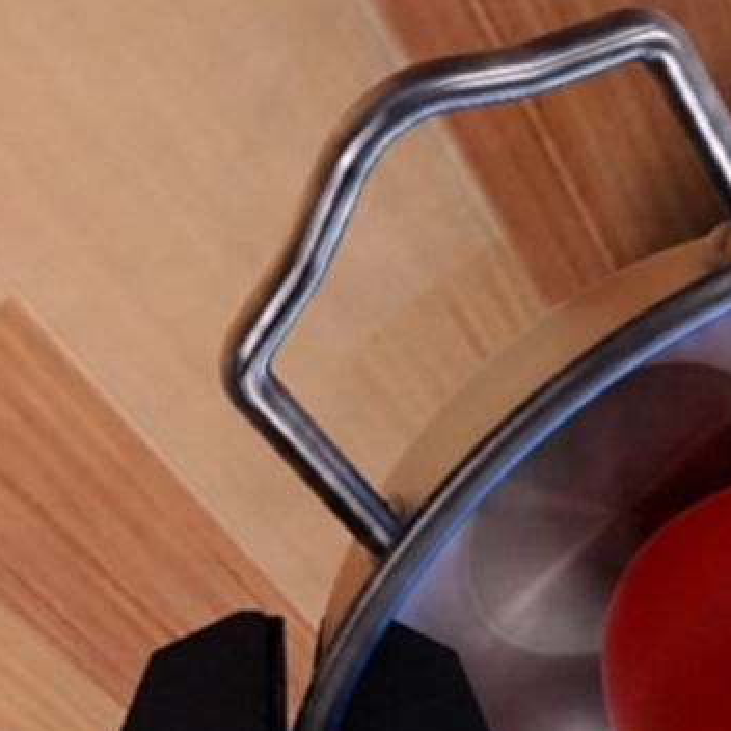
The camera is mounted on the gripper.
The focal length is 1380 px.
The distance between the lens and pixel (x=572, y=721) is 15.6 centimetres.
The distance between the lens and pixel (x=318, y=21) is 17.5 centimetres.
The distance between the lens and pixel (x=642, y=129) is 20.3 centimetres.
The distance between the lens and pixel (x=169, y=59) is 16.9 centimetres.
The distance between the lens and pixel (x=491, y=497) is 13.7 centimetres.
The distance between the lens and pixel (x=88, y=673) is 21.3 centimetres.
